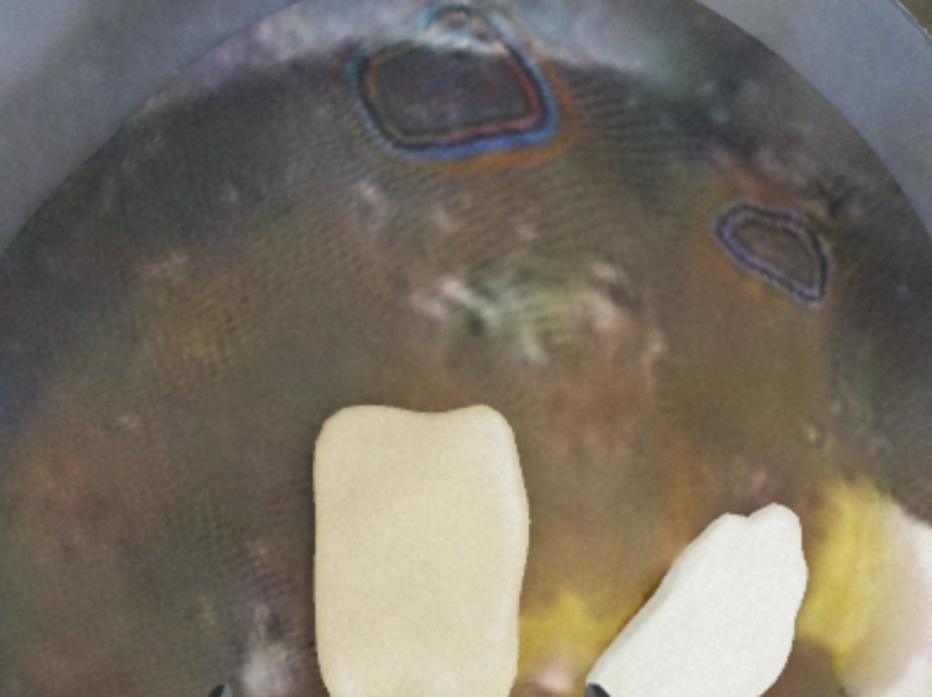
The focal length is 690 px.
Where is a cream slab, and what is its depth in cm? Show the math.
Location: (401, 577)
Edge pixels: (315, 563), (526, 563)
Size in pixels = 526 − 315 = 211 px
Real size ≈ 4.9 cm
Depth = focal length × real size ÷ size in pixels = 690 × 4.9 ÷ 211 = 16.0 cm
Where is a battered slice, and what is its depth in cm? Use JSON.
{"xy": [738, 563], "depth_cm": 15.7}
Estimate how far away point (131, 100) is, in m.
0.15
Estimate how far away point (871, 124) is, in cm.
13.7
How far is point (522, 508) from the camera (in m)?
0.16
